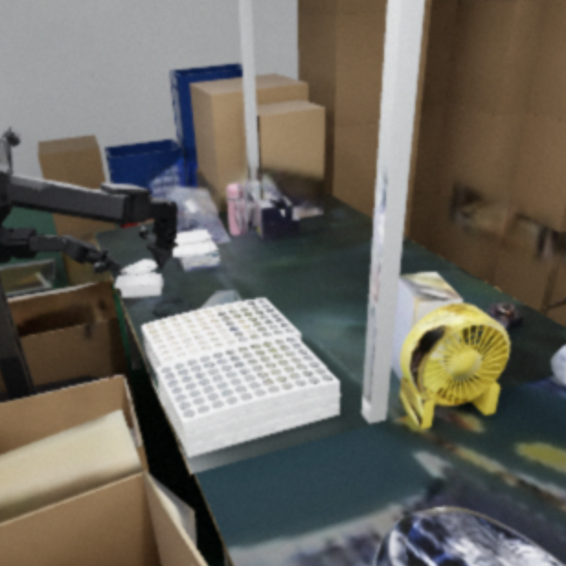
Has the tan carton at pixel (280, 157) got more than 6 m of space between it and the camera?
No
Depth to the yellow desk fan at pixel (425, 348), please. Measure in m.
I'd estimate 1.36 m.
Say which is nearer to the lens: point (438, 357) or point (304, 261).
Point (438, 357) is closest.
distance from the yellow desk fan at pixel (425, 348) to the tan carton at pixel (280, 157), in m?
Just about 1.60 m.
